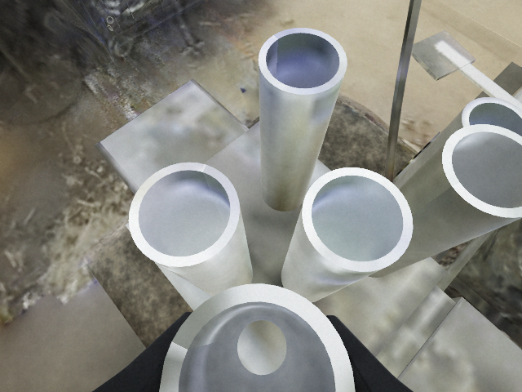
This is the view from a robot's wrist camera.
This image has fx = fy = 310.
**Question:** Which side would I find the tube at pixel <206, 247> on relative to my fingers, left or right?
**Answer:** left

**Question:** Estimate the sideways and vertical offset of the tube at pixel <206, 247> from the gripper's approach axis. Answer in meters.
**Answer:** 0.045 m left and 0.052 m down

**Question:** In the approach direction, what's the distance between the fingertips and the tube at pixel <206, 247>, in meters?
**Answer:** 0.133 m

